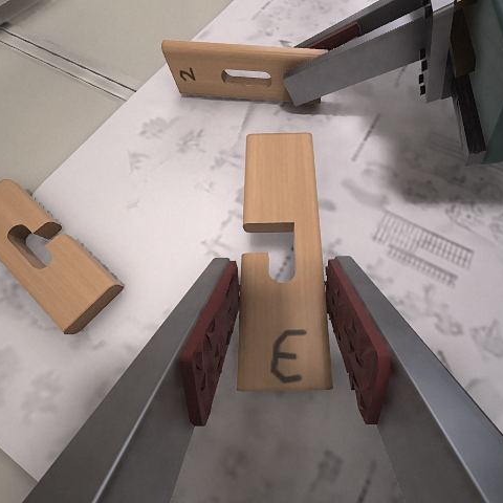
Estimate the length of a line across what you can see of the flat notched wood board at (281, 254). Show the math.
Physical size ≈ 9.1 cm
Edges: (280, 133), (284, 390)
Apparent size = √((284 - 280)² + (390 - 133)²) = 257 px
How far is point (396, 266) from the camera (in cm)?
11.5
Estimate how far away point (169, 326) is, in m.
0.04
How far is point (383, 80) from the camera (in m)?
0.16
